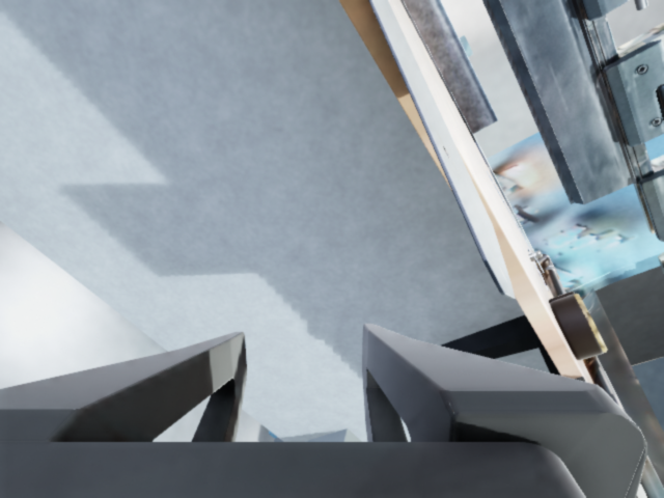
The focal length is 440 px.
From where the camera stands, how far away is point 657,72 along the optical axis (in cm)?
63.8

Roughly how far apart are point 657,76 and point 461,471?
80.3 cm

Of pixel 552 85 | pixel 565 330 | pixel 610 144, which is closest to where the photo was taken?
pixel 565 330

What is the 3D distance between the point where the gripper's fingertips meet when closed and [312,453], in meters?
0.082

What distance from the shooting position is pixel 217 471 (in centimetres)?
4.1

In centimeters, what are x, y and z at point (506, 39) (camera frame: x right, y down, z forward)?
(26.0, -31.1, 65.9)

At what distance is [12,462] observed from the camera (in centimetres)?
4.2

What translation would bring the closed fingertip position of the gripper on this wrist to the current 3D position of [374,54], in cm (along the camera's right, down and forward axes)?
(3.4, -14.8, 14.8)

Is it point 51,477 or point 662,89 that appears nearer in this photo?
point 51,477

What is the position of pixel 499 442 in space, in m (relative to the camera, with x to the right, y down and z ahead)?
(0.016, 0.019, 0.043)

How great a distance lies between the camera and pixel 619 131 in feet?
2.326

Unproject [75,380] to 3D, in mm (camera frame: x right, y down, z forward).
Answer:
(-36, 18, 62)

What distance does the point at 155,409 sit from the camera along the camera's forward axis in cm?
6.6

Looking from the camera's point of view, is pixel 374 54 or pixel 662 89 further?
pixel 662 89

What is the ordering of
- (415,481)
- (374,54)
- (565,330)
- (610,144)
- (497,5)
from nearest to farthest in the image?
(415,481)
(374,54)
(565,330)
(497,5)
(610,144)

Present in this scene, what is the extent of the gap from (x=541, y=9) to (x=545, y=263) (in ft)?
1.168

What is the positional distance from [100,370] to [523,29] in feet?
2.392

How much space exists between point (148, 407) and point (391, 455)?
1.53 inches

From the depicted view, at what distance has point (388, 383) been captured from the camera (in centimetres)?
7.8

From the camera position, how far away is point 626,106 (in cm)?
67.1

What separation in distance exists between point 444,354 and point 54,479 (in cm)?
5.2

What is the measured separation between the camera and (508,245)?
0.350 meters

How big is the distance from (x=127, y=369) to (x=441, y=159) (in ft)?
0.444

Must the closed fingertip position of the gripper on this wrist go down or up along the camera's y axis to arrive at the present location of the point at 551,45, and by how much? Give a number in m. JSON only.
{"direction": "up", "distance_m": 0.326}

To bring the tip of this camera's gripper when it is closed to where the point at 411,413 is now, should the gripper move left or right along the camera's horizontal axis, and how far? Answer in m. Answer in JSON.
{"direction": "right", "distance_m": 0.019}

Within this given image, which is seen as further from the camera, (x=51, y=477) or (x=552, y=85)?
(x=552, y=85)

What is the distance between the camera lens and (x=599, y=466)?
0.149ft
